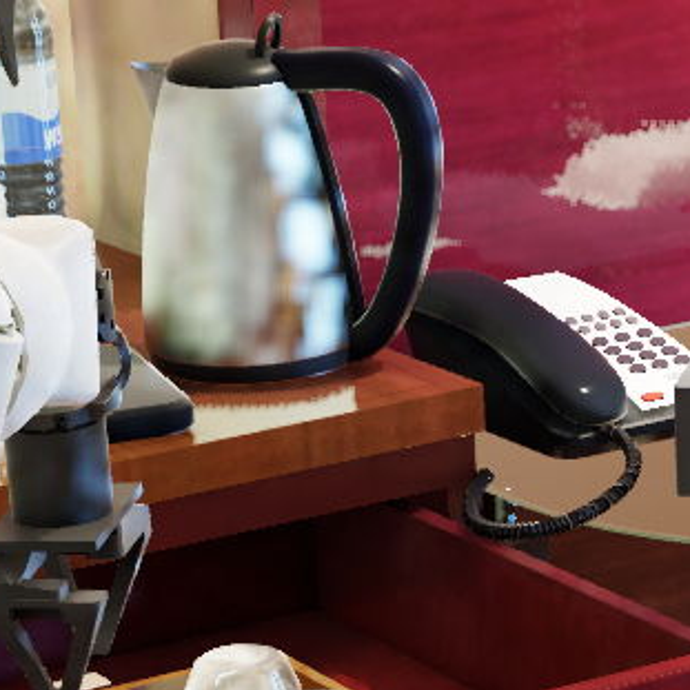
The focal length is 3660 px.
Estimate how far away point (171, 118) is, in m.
2.402
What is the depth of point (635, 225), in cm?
276.7
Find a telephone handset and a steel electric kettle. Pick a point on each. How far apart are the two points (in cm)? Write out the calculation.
Telephone handset: at (597, 384), depth ≈ 246.5 cm
Steel electric kettle: at (258, 183), depth ≈ 238.6 cm
Offset across the image ≈ 26.2 cm
Depth offset = 246.5 − 238.6 = 7.9 cm
Straight-line distance = √(offset across the image² + depth offset²) = √(26.2² + 7.9²) = 27.4 cm
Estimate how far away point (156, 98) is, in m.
2.439
